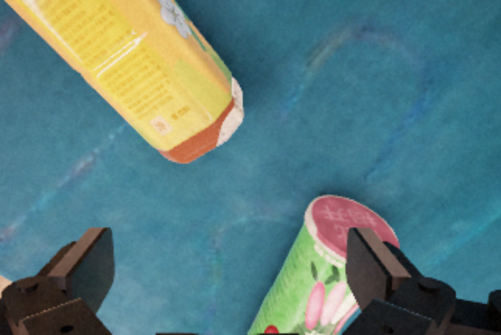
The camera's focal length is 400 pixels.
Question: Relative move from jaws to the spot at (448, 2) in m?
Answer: 0.132 m right, 0.103 m up and 0.118 m forward, gripper frame.

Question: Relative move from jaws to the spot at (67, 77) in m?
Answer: 0.118 m left, 0.058 m up and 0.154 m forward, gripper frame.

